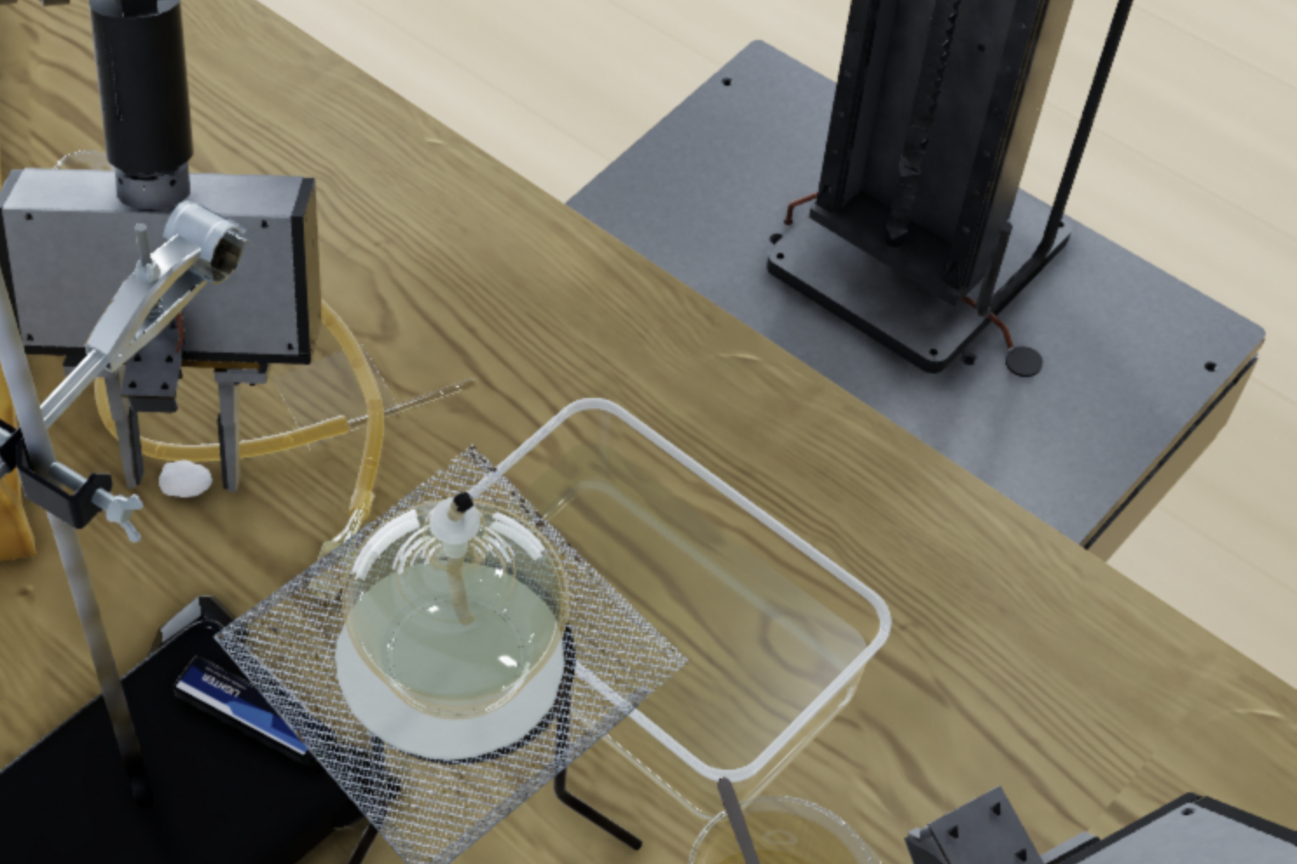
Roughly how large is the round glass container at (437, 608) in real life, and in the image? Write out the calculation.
Physical span ≈ 9.1 cm
Edge pixels: (379, 678), (532, 525)
Span in the image = sqrt((532 - 379)^2 + (678 - 525)^2) = 216 px
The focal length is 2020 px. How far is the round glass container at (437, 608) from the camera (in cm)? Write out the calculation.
Depth = focal length * physical span / span in the image = 2020 * 9.1 / 216 = 85.1 cm
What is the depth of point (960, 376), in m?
1.561
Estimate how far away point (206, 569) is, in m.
1.066
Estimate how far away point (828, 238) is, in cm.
162.5
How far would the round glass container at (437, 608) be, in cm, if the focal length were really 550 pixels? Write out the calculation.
Depth = focal length * physical span / span in the image = 550 * 9.1 / 216 = 23.2 cm
